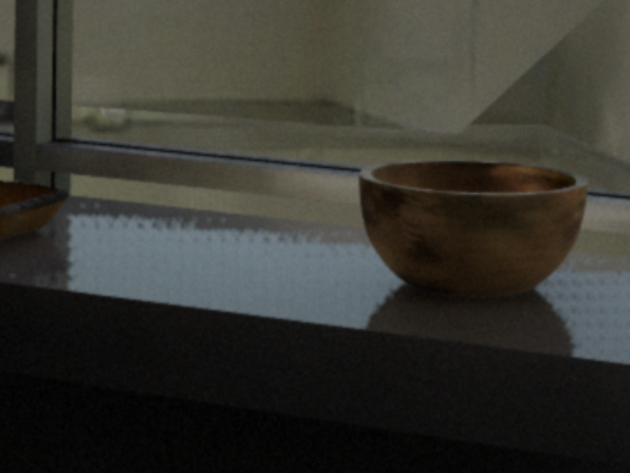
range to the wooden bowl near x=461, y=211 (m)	3.11
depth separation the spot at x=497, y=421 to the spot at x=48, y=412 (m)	0.95
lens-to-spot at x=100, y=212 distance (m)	3.75
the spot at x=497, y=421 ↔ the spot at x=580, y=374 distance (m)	0.12
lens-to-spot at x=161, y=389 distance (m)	3.12
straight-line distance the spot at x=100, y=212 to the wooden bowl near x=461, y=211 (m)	0.81
